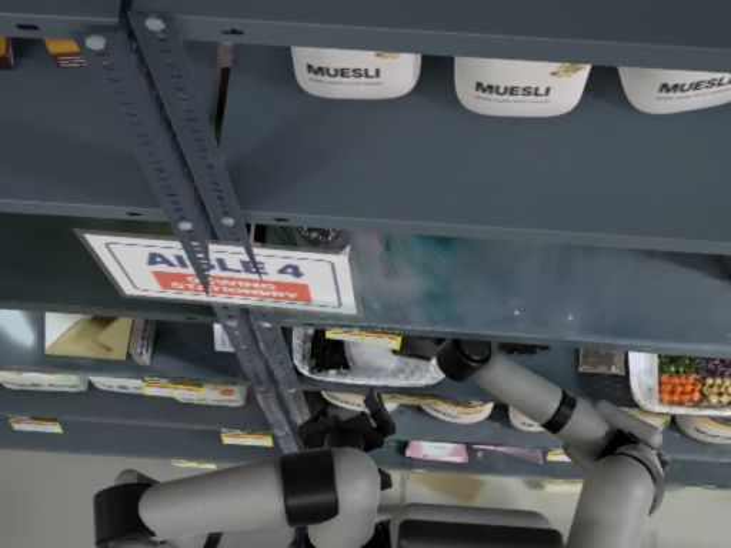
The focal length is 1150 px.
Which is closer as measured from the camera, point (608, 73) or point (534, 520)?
point (608, 73)

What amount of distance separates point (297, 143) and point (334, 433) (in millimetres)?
591

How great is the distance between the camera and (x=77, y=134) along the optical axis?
1.226 m

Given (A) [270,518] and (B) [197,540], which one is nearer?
(A) [270,518]

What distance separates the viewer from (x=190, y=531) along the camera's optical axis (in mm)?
1342

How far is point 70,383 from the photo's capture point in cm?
224.4

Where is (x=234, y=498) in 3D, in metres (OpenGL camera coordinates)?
(-0.151, -0.259, -1.321)

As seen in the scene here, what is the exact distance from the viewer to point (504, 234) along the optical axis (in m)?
1.185

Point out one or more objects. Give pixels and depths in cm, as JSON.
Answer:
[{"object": "white basket", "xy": [644, 370], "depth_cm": 189.7}, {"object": "aisle sign", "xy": [120, 259], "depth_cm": 134.8}]

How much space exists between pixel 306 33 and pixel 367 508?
676 millimetres

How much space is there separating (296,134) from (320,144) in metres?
0.028

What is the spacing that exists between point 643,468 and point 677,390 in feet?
1.793

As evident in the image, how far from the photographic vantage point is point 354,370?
1912mm

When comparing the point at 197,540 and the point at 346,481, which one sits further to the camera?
the point at 197,540

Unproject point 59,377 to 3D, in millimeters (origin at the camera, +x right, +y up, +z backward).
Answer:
(-591, -200, -2209)

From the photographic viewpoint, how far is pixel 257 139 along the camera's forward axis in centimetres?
120.9

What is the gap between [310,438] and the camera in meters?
1.691

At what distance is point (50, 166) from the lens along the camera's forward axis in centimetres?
121.5
